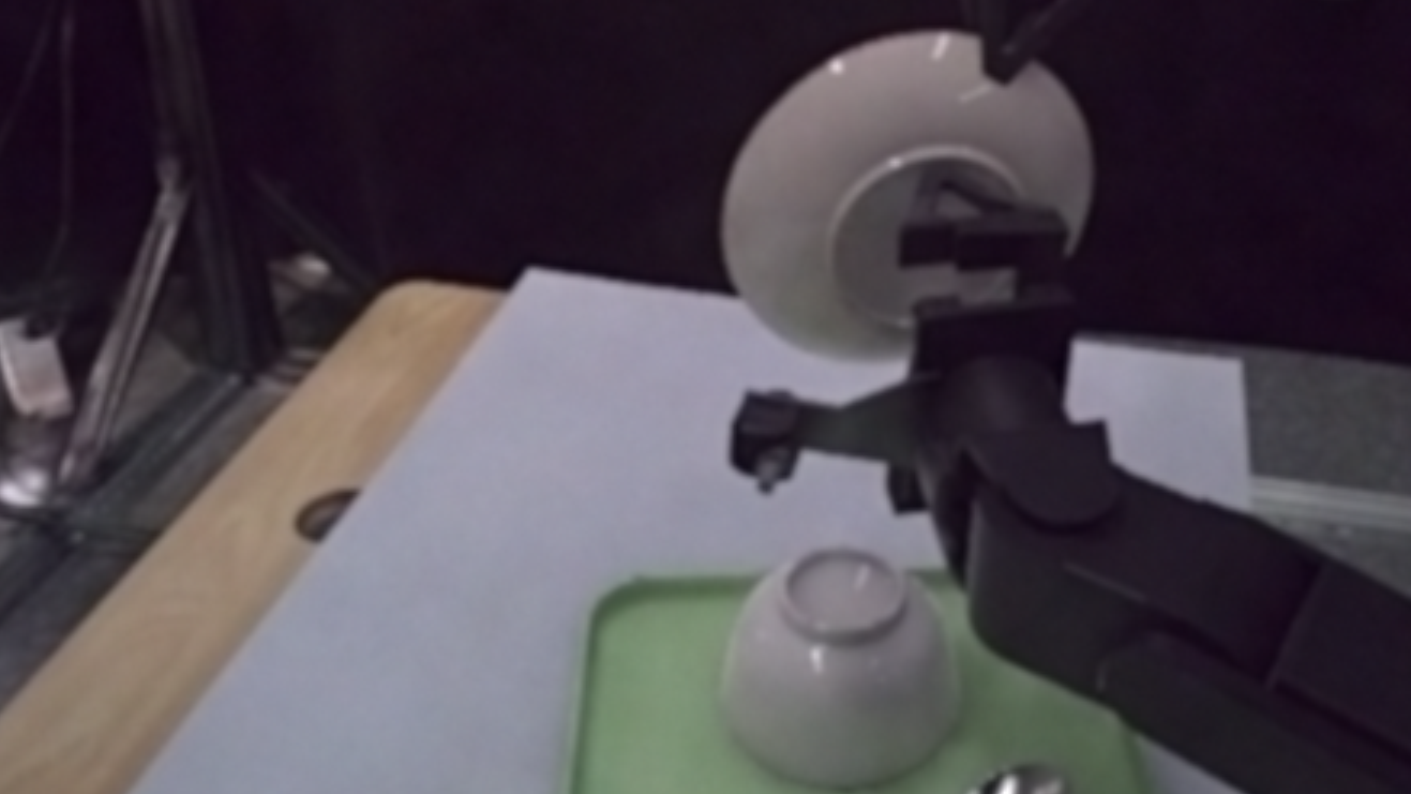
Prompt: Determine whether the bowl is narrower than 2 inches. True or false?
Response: false

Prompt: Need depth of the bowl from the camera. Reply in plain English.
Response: Estimated at 26.2 inches.

